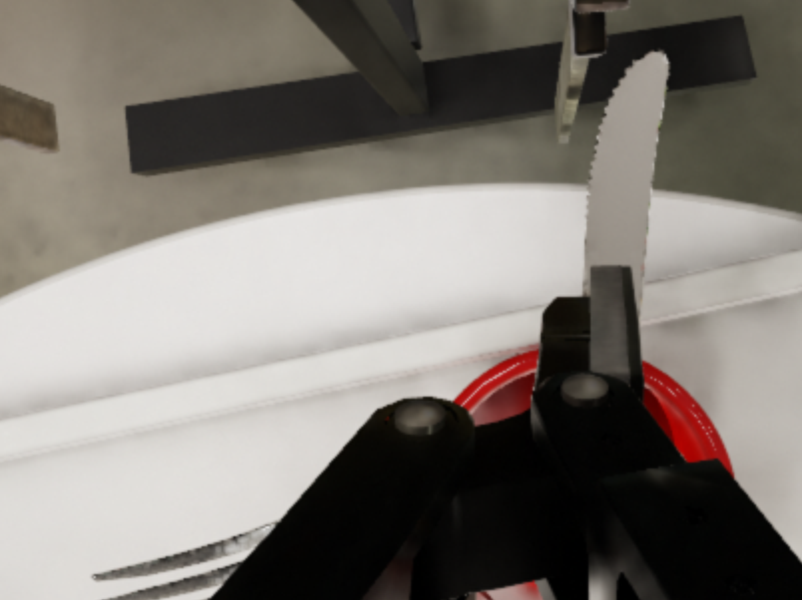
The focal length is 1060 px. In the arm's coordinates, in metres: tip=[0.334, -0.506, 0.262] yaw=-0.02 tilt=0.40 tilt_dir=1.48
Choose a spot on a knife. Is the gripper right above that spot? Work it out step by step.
Knife: pixel (643, 108)
Spot straight below the gripper: (645, 288)
Error right in the picture ≈ -0.013 m
Error up in the picture ≈ 0.044 m
Picture right, in the arm's axes = (cos(yaw), sin(yaw)) = (cos(-0.02), sin(-0.02)) = (1.000, -0.020)
Picture up, in the arm's axes = (-sin(yaw), cos(yaw)) = (0.020, 1.000)
Move = error right * picture right + error up * picture up = -0.013 * (1.000, -0.020) + 0.044 * (0.020, 1.000) = (-0.012, 0.044) m
Target = tip + move = (0.334, -0.506) + (-0.012, 0.044) = (0.322, -0.462) m
Distance to move = sqrt((-0.012)^2 + 0.044^2) = 0.046 m
Lined up (within 0.02 m)? 0.046 >= 0.02, so no
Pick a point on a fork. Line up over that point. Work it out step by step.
Fork: pixel (144, 567)
Spot straight below the gripper: (645, 288)
Error right in the picture ≈ -0.126 m
Error up in the picture ≈ -0.064 m
Picture right, in the arm's axes = (cos(yaw), sin(yaw)) = (cos(-0.02), sin(-0.02)) = (1.000, -0.020)
Picture up, in the arm's axes = (-sin(yaw), cos(yaw)) = (0.020, 1.000)
Move = error right * picture right + error up * picture up = -0.126 * (1.000, -0.020) + (-0.064) * (0.020, 1.000) = (-0.127, -0.061) m
Target = tip + move = (0.334, -0.506) + (-0.127, -0.061) = (0.207, -0.567) m
Distance to move = sqrt((-0.127)^2 + (-0.061)^2) = 0.141 m
Lined up before the move (within 0.02 m)? 0.141 >= 0.02, so no
